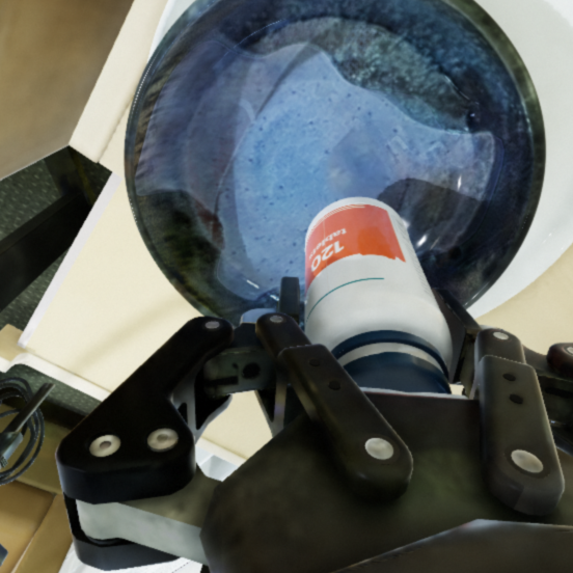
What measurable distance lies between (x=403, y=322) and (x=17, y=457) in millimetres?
1579

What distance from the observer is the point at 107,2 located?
369 mm

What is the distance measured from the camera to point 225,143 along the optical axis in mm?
219

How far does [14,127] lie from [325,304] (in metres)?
0.37

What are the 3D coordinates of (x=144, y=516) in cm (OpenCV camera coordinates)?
(-2.5, 4.0, 7.1)

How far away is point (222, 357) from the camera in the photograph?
0.11m

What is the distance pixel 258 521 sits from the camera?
6.3 cm

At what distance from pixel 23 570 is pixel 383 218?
1.47m

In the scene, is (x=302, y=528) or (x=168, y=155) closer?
(x=302, y=528)

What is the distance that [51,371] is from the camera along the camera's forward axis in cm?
41.2

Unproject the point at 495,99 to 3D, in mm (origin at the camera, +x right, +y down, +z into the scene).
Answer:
(88, -79, 169)

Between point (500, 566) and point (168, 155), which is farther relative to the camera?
point (168, 155)

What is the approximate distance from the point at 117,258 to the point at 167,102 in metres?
0.18

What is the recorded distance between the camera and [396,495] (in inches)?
2.62

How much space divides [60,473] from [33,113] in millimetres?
413

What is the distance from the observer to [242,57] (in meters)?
0.19

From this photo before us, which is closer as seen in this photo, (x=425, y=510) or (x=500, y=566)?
(x=500, y=566)

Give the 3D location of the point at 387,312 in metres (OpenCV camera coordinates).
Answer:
(0.031, 0.008, 0.125)

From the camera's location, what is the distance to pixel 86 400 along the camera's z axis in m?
1.49

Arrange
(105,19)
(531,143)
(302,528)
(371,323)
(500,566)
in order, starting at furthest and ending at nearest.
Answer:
(105,19), (531,143), (371,323), (302,528), (500,566)

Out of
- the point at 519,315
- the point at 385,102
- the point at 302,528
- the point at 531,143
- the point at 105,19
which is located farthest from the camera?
the point at 105,19

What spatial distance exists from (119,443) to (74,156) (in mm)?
1022

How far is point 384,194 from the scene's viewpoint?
232 millimetres
